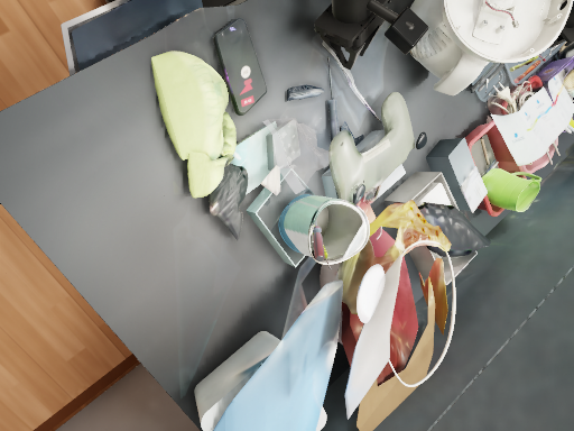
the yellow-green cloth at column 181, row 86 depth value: 540 millimeters
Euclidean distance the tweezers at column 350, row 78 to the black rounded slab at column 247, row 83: 194 millimeters
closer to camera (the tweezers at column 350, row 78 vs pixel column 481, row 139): The tweezers at column 350, row 78
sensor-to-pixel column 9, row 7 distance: 1062 millimeters
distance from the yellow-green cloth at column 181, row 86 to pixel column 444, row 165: 503 millimeters
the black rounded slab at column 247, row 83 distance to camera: 594 millimeters
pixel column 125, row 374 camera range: 1217 millimeters
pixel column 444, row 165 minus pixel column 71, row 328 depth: -458 millimeters
